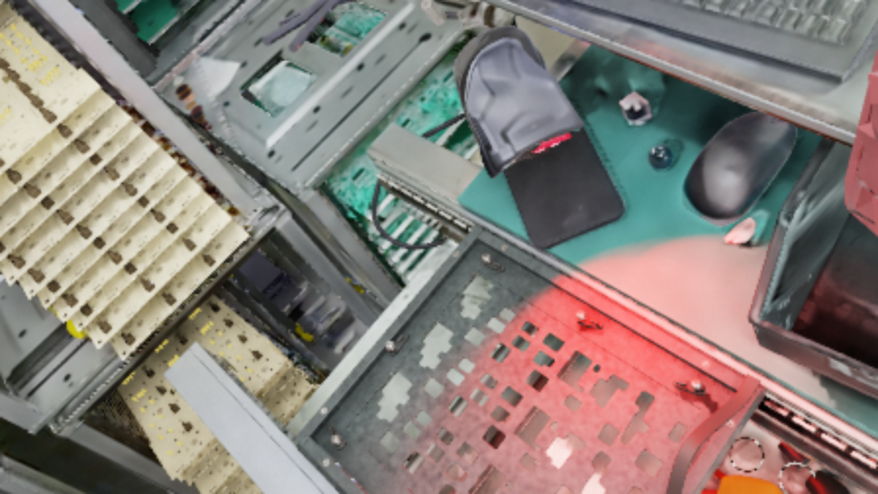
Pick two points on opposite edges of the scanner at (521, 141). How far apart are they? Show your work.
True span: about 7.1 cm
Edge pixels: (482, 161), (576, 113)
Apparent span = sqrt((576 - 482)^2 + (161 - 113)^2) = 106 px
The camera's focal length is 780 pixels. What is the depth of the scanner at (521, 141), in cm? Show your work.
Depth = focal length * true span / apparent span = 780 * 7.1 / 106 = 52.2 cm
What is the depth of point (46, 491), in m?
0.820
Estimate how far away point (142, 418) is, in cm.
89.3
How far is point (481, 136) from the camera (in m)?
0.533
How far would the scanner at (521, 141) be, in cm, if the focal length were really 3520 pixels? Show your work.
Depth = focal length * true span / apparent span = 3520 * 7.1 / 106 = 235.8 cm
